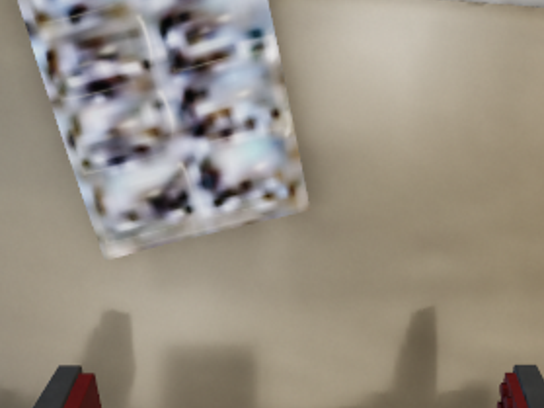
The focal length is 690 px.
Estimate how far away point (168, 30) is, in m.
0.20
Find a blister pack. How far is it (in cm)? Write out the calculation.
Position in the image: (151, 110)
Edges: (49, 97), (276, 40)
Size in the image = sqrt((276 - 49)^2 + (97 - 40)^2) = 234 px
Real size: about 6.9 cm
Distance = focal length * real size / size in the image = 690 * 6.9 / 234 = 20.3 cm
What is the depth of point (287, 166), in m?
0.21
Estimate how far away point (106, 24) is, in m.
0.20
